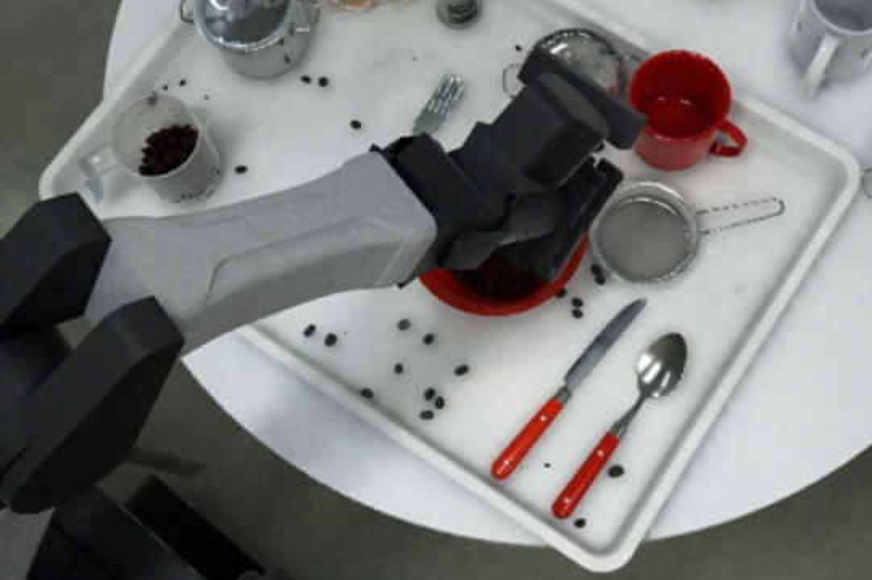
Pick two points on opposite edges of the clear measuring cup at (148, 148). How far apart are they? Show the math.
Actual size ≈ 10.4 cm
Endpoints: (93, 149), (214, 147)
Size in pixels = √((214 - 93)² + (149 - 147)²) = 121 px
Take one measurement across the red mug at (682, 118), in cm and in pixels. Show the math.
Actual size ≈ 10.7 cm
Endpoints: (665, 51), (694, 163)
Size in pixels = √((694 - 665)² + (163 - 51)²) = 116 px
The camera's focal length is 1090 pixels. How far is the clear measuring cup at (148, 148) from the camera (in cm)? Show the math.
Distance = focal length × actual size / size in pixels = 1090 × 10.4 / 121 = 93.7 cm
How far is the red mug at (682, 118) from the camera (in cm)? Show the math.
Distance = focal length × actual size / size in pixels = 1090 × 10.7 / 116 = 100.5 cm
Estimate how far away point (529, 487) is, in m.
0.960
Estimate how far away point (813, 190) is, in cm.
102.4
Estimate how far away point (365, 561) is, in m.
1.656
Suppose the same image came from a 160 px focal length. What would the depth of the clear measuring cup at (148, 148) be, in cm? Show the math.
Distance = focal length × actual size / size in pixels = 160 × 10.4 / 121 = 13.8 cm
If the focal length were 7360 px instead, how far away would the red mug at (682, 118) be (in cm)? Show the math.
Distance = focal length × actual size / size in pixels = 7360 × 10.7 / 116 = 678.9 cm
